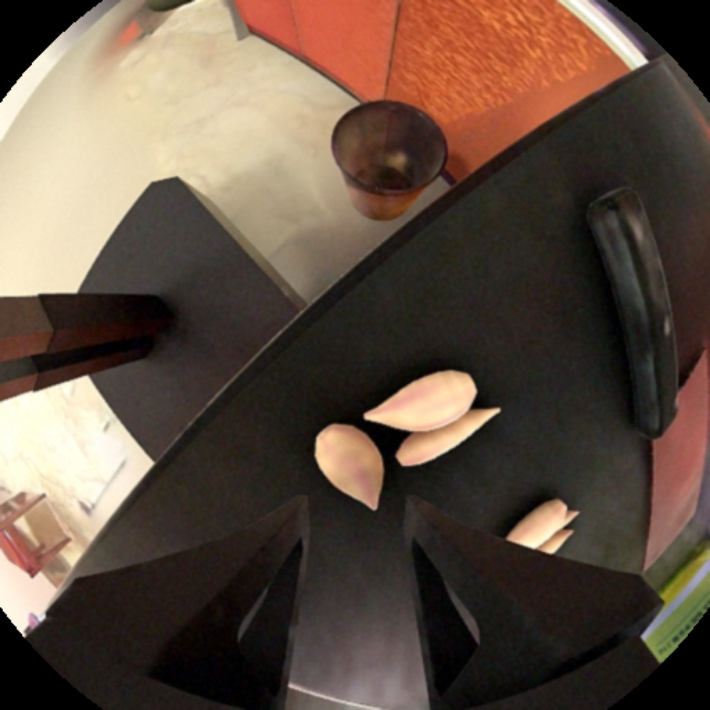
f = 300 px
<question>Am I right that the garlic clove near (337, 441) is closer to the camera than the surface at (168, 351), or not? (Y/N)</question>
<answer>Y</answer>
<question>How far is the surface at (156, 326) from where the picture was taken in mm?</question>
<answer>562</answer>
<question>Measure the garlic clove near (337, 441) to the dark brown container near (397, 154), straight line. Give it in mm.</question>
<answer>870</answer>
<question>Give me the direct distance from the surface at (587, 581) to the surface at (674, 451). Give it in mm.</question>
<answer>177</answer>
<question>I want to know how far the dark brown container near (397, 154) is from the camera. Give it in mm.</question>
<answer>711</answer>
